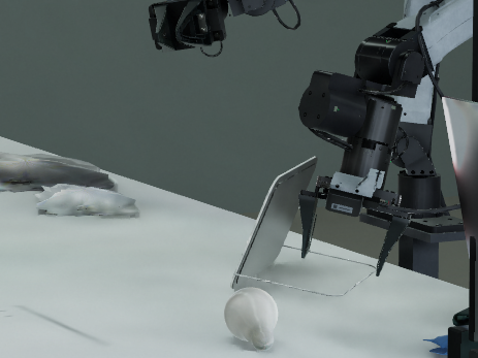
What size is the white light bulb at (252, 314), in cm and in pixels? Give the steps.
Physical size ≈ 6.7 cm
Opposite edges: (227, 300), (274, 327)
Apparent size = √((274 - 227)² + (327 - 300)²) = 54 px
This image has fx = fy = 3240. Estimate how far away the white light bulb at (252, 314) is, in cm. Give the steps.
Distance from the camera = focal length × physical size / apparent size = 3240 × 6.7 / 54 = 402.0 cm
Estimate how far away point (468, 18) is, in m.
3.96
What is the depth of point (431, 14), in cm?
394.2
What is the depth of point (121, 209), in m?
4.87
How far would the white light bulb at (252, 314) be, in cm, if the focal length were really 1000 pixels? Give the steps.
Distance from the camera = focal length × physical size / apparent size = 1000 × 6.7 / 54 = 124.1 cm
